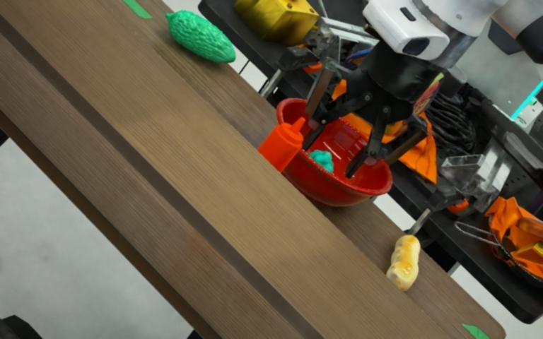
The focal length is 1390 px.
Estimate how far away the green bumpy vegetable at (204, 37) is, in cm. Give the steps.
Actual size: about 9.5 cm
Edges: (167, 18), (236, 55)
Size in pixels = sqrt((236 - 167)^2 + (55 - 18)^2) = 78 px
Distance = focal length * actual size / size in pixels = 1390 * 9.5 / 78 = 169.3 cm
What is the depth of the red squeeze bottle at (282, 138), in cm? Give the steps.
Actual size: about 3.4 cm
Edges: (272, 130), (298, 150)
Size in pixels = sqrt((298 - 272)^2 + (150 - 130)^2) = 33 px
Distance = focal length * actual size / size in pixels = 1390 * 3.4 / 33 = 143.2 cm
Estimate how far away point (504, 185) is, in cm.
191.3
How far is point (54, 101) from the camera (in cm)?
140.0
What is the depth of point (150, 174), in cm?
114.7
